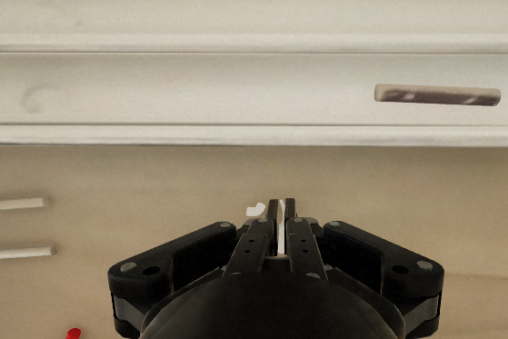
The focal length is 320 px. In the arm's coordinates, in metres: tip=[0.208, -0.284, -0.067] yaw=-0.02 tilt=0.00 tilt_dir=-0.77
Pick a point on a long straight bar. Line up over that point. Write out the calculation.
Long straight bar: pixel (24, 200)
Where the gripper would land: (282, 205)
Error right in the picture ~ -0.174 m
Error up in the picture ~ 0.006 m
Picture right, in the arm's axes = (cos(yaw), sin(yaw)) = (cos(-0.02), sin(-0.02)) = (1.000, -0.020)
Picture up, in the arm's axes = (-sin(yaw), cos(yaw)) = (0.020, 1.000)
Move = error right * picture right + error up * picture up = -0.174 * (1.000, -0.020) + 0.006 * (0.020, 1.000) = (-0.174, 0.009) m
New position = tip + move = (0.208, -0.284) + (-0.174, 0.009) = (0.034, -0.275) m
Length of the move = sqrt((-0.174)**2 + 0.009**2) = 0.174 m
Lined up before moving (within 0.02 m)? 0.174 >= 0.02, so no
